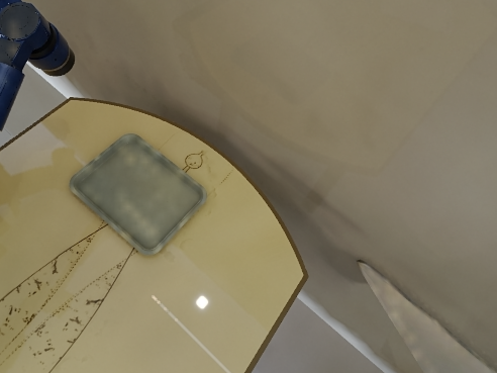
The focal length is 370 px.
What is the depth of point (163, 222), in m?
0.94
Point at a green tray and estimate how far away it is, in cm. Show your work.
Position in the image: (167, 192)
Opposite edges: (108, 223), (166, 157)
Size in the image = sqrt((166 - 108)**2 + (223 - 157)**2) = 88 px
Physical size ~ 22.9 cm
Distance from the camera = focal length * physical size / size in the image = 370 * 22.9 / 88 = 96.3 cm
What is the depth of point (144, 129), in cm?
108.5
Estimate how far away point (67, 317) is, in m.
0.81
